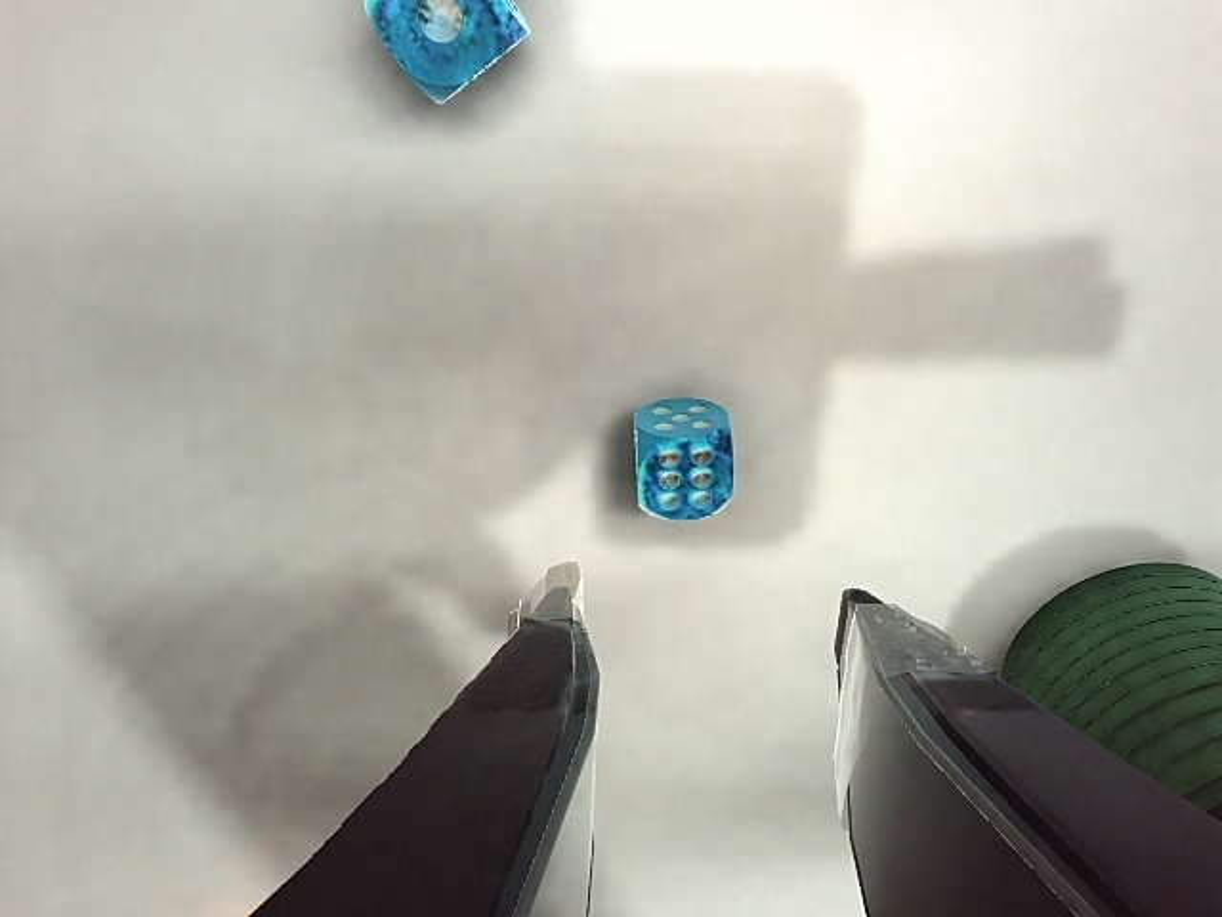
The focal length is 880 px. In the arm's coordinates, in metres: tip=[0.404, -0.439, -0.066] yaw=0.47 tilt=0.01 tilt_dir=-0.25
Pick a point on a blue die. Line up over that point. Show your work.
Blue die: pixel (701, 482)
Going straight down, the gripper lands at: (685, 489)
Error right in the picture ≈ 0.002 m
Error up in the picture ≈ 0.001 m
Picture right, in the arm's axes = (cos(yaw), sin(yaw)) = (cos(0.47), sin(0.47)) = (0.892, 0.453)
Picture up, in the arm's axes = (-sin(yaw), cos(yaw)) = (-0.453, 0.892)
Move = error right · picture right + error up · picture up = 0.002 · (0.892, 0.453) + 0.001 · (-0.453, 0.892) = (0.001, 0.002) m
Goal = tip + move = (0.404, -0.439) + (0.001, 0.002) = (0.405, -0.437) m
Distance to move = √(0.001² + 0.002²) = 0.002 m
Lined up before moving (within 0.02 m)? 0.002 < 0.02, so yes
